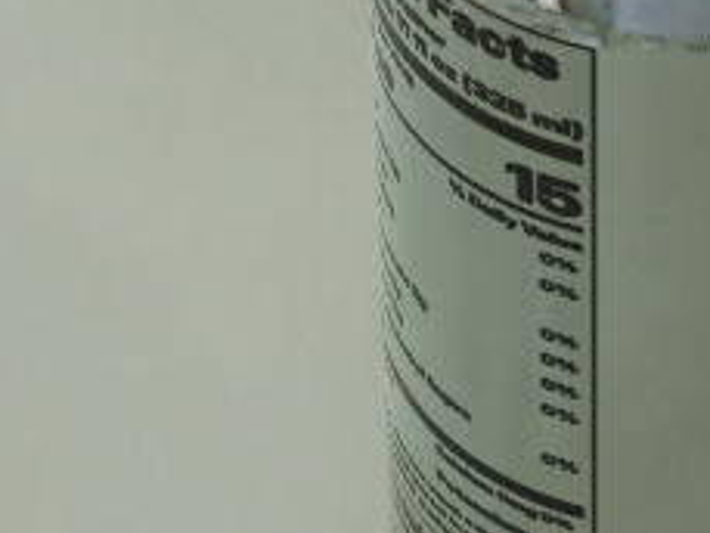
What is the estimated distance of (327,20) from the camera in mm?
682

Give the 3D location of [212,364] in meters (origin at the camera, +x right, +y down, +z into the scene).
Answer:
(-0.016, 0.011, 0.643)

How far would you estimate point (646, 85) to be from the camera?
0.471 metres

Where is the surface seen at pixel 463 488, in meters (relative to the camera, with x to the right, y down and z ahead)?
(0.010, 0.020, 0.520)

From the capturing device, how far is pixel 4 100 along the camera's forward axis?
67.3 centimetres

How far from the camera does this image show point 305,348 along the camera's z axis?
644 mm

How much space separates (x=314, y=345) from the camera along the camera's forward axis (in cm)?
64.4

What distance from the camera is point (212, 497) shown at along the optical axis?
0.628m

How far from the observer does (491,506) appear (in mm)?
518

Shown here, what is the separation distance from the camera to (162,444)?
63.4 cm

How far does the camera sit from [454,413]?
51.4cm
